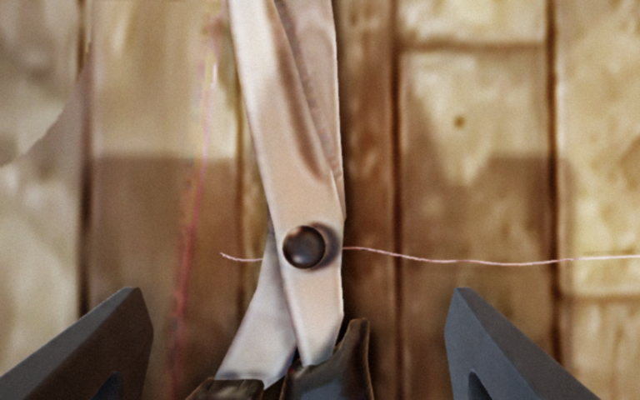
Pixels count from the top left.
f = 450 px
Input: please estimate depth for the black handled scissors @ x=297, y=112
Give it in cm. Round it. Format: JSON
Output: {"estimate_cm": 9}
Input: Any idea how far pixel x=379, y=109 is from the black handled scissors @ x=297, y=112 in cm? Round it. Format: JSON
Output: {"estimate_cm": 2}
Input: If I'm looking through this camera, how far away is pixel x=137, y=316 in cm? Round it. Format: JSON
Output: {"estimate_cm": 8}
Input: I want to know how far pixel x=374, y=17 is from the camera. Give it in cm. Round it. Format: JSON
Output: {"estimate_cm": 10}
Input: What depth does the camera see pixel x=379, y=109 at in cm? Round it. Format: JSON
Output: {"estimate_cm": 10}
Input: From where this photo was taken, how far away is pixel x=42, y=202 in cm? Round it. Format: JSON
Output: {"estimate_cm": 10}
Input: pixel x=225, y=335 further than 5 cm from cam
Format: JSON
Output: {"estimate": true}
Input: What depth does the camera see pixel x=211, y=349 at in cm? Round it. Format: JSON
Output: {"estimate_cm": 10}
